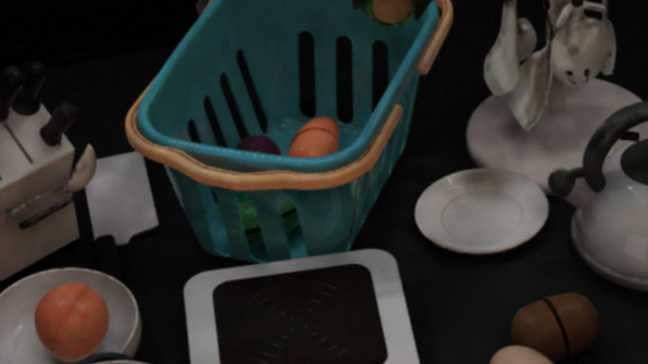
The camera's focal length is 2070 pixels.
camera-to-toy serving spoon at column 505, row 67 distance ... 1.58 m.
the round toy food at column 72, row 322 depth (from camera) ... 1.42 m.
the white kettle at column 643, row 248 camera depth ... 1.45 m.
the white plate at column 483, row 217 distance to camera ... 1.55 m.
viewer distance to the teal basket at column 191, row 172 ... 1.42 m.
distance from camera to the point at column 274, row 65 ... 1.64 m.
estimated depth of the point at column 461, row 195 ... 1.57 m.
